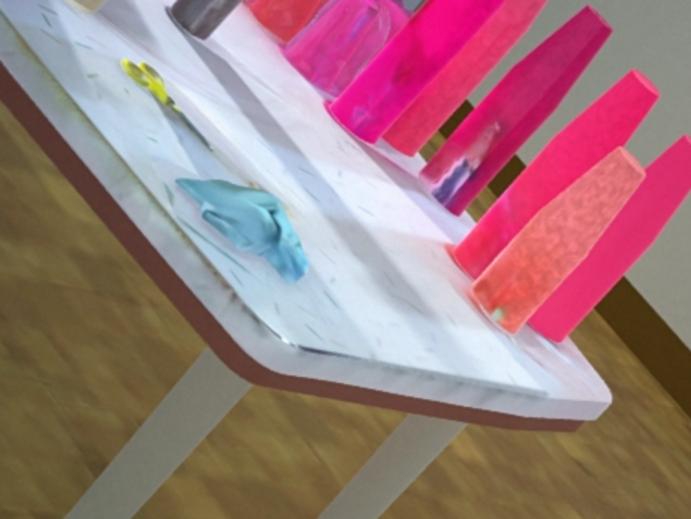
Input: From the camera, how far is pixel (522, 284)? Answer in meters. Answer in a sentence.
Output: The estimated depth of pixel (522, 284) from the camera is 2.69 m.
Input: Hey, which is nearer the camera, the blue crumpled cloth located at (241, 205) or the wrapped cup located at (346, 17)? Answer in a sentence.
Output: Comparing the blue crumpled cloth located at (241, 205) and the wrapped cup located at (346, 17), the smaller distance from the camera belongs to the blue crumpled cloth.
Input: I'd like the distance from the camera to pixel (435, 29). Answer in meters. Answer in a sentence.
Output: The depth of pixel (435, 29) is 2.86 m.
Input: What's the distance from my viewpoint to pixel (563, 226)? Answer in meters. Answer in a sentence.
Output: Pixel (563, 226) has a depth from the camera of 2.67 m.
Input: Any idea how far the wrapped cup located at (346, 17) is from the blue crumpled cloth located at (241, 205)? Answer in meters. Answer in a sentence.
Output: The Euclidean distance from the wrapped cup located at (346, 17) to the blue crumpled cloth located at (241, 205) measures 0.63 m.
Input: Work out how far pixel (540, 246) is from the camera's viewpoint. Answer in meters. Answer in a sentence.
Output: The distance between the camera and pixel (540, 246) comes out to 2.68 m.
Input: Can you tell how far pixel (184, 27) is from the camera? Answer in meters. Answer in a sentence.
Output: The camera is separated from pixel (184, 27) by 2.77 m.
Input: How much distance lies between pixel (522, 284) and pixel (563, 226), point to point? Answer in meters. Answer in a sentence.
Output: As the crow flies, pixel (522, 284) to pixel (563, 226) is 0.08 m.
